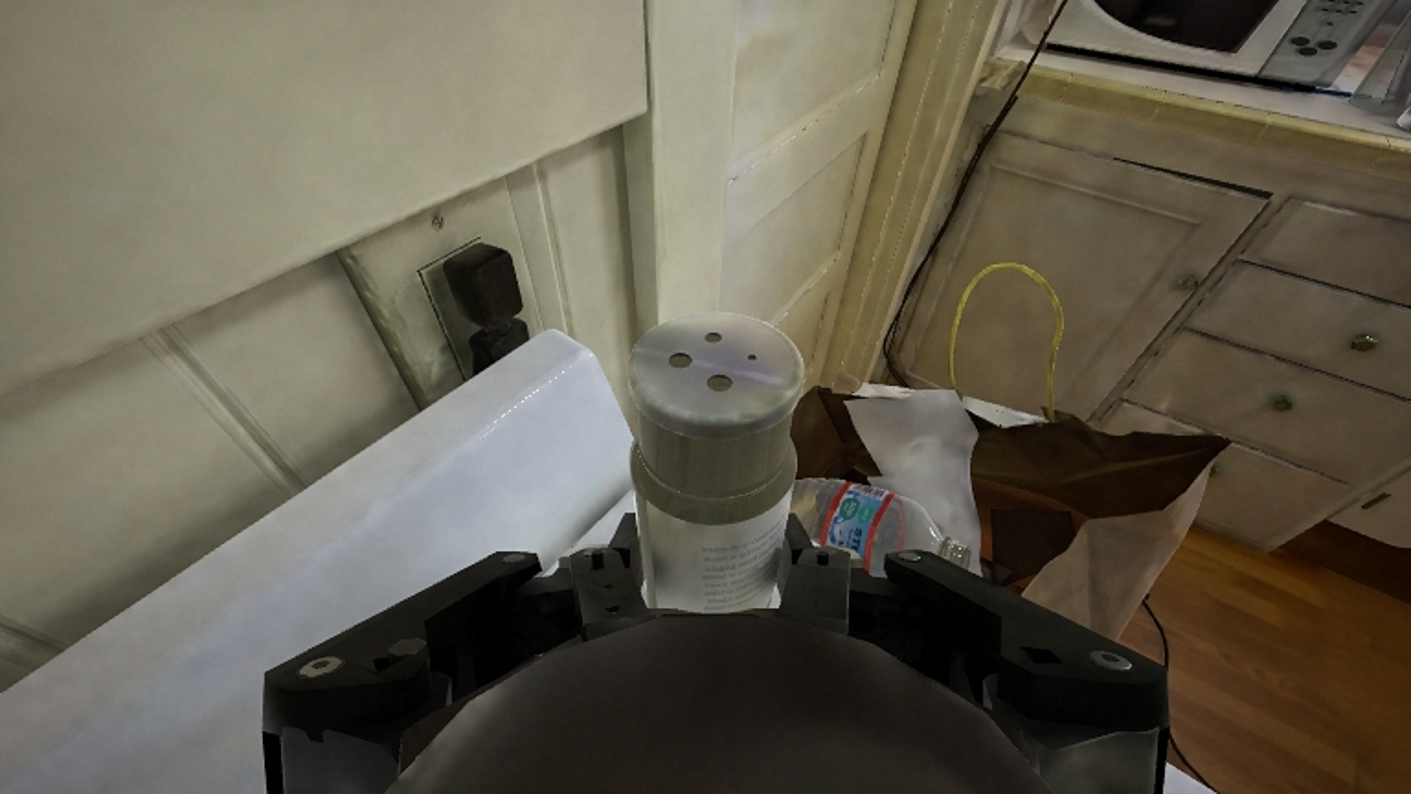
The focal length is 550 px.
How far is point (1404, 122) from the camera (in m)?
0.867
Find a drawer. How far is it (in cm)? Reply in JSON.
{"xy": [1257, 300], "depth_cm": 104.0}
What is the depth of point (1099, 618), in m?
0.451
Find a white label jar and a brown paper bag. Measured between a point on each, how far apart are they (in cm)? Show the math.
White label jar: pixel (737, 458), depth ≈ 11.6 cm
Brown paper bag: pixel (1097, 543), depth ≈ 39.5 cm
Gap across the image ≈ 29.1 cm
Depth gap = 39.5 - 11.6 = 27.9 cm
Total distance = sqrt(gap across the image^2 + depth gap^2) = sqrt(29.1^2 + 27.9^2) = 40.3 cm
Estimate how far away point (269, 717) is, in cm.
8.1
